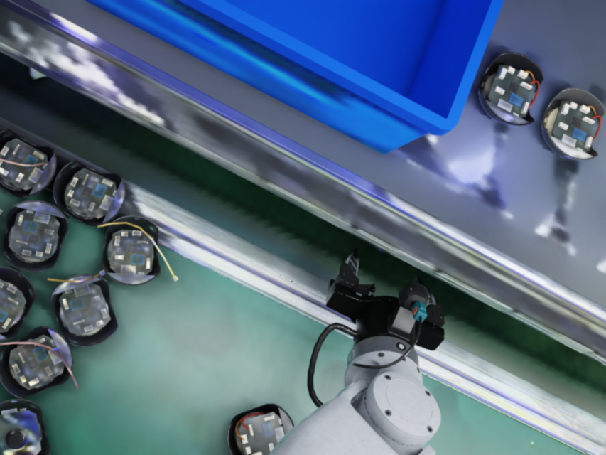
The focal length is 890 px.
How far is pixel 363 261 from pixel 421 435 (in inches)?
13.65

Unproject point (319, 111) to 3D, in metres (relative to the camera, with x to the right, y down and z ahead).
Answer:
(0.016, -0.116, 0.889)

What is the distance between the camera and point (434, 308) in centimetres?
103.7

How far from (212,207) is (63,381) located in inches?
10.81

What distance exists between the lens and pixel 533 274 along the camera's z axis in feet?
3.041

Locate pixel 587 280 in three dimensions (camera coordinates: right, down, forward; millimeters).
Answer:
(312, 58, 980)

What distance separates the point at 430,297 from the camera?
1.062 meters

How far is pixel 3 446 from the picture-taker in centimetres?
94.0

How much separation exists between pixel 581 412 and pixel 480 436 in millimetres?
152

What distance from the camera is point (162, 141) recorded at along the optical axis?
109.1cm

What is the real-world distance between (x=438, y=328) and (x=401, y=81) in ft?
0.950

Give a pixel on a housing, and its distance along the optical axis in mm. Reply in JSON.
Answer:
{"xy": [149, 225], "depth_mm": 1041}

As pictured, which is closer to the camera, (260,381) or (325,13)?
(325,13)

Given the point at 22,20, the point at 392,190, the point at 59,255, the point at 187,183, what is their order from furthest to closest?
the point at 187,183, the point at 59,255, the point at 392,190, the point at 22,20

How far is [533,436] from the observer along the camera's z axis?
117.2 centimetres

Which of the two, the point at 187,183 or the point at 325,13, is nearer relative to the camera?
the point at 325,13

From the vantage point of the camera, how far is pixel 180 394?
1041 mm

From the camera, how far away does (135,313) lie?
3.415ft
